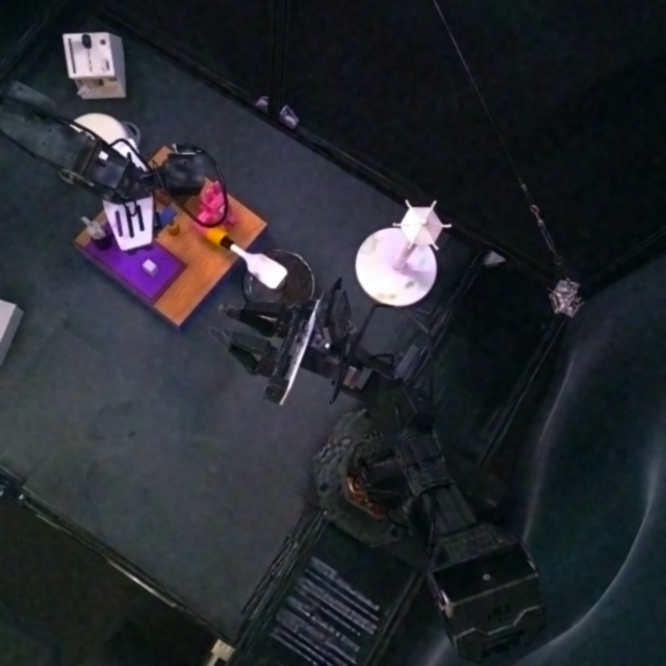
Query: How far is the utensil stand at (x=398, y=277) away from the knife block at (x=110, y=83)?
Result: 57.9 centimetres
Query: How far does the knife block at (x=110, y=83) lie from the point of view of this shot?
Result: 117.6 centimetres
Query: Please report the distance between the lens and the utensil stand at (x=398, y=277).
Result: 118.3 centimetres
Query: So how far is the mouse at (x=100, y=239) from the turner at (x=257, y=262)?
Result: 23.9 centimetres
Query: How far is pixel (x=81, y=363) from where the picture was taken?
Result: 111.1 centimetres
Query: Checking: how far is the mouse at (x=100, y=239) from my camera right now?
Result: 106.5 centimetres
